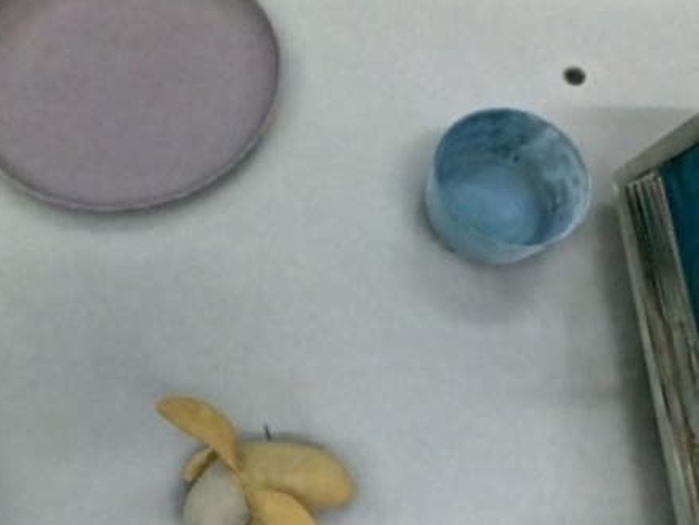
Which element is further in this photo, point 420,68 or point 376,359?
point 420,68

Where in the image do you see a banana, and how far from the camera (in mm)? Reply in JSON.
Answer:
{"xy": [275, 475], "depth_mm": 303}

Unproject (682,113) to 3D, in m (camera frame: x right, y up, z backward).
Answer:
(0.294, 0.133, -0.496)

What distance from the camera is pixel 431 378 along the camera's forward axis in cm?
38.6

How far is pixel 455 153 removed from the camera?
1.437 ft

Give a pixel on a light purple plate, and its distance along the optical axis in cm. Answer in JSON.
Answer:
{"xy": [192, 92], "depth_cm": 43.4}

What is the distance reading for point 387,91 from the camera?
46.4 centimetres

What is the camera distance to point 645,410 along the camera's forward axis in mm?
401

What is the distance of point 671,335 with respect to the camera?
0.36m

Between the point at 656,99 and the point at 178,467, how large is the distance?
510 mm

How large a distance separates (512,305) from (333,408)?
16.0cm

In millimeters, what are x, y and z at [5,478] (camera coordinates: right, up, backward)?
(-231, -145, -323)

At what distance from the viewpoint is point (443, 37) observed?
1.614ft

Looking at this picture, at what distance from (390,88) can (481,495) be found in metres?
0.34

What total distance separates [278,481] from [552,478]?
0.648 feet

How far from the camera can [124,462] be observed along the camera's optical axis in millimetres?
337

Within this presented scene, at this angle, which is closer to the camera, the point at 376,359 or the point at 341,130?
the point at 376,359

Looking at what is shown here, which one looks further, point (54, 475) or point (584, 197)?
point (584, 197)

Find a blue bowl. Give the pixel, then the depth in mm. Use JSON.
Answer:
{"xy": [481, 175], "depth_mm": 443}

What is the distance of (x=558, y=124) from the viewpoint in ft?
1.56
